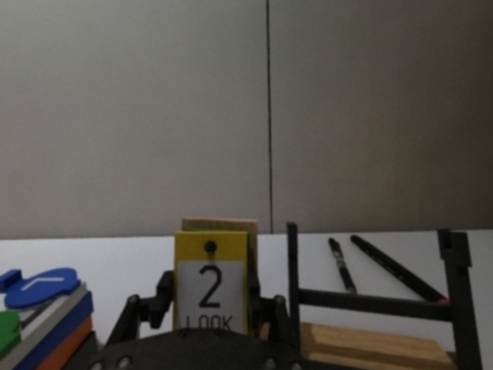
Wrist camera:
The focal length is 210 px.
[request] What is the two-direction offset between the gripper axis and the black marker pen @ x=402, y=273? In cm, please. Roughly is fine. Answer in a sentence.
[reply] The sideways and vertical offset from the gripper's axis to the black marker pen @ x=402, y=273 is 23 centimeters right and 6 centimeters down.
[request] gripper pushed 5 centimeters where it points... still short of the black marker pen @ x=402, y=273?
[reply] Yes
